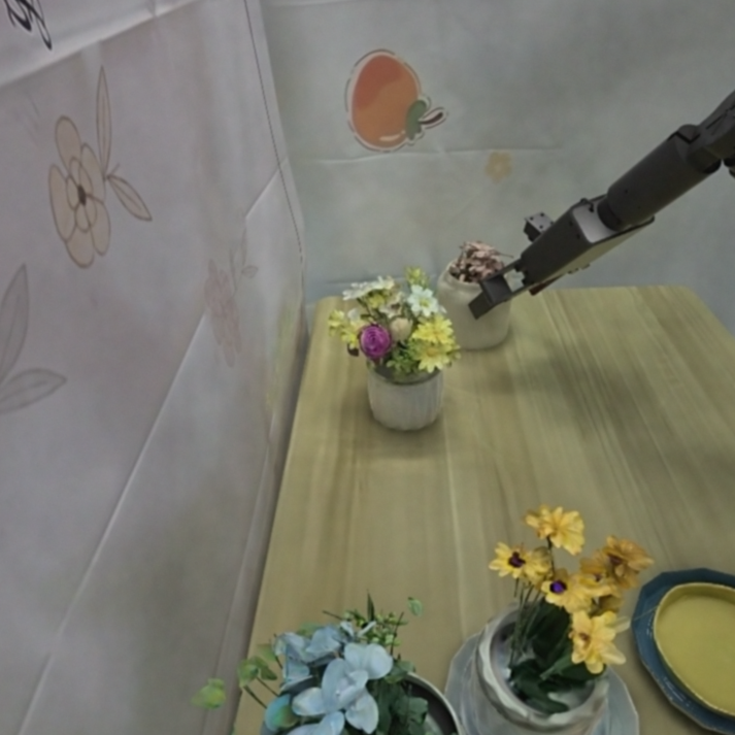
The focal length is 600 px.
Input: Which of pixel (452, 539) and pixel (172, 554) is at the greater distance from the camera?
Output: pixel (452, 539)
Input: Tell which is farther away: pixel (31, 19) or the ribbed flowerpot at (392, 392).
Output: the ribbed flowerpot at (392, 392)
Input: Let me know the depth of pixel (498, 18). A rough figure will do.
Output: 74 cm
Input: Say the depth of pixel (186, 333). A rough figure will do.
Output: 44 cm
